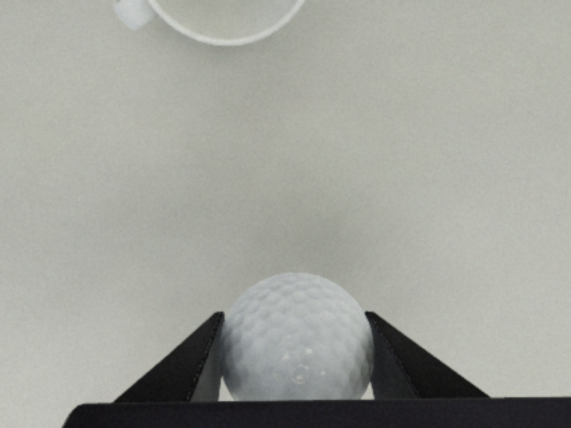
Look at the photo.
nearest to cam (point (360, 232)|point (30, 3)) = Point (360, 232)
point (143, 317) or point (325, 281) farther away = Point (143, 317)
distance from point (360, 232) to point (428, 290) = 5.6cm
point (268, 100)/point (428, 290) closer to camera = Point (428, 290)
estimated depth of point (316, 4) = 43.8cm
Euclidean distance point (325, 281) to point (268, 100) = 27.2cm
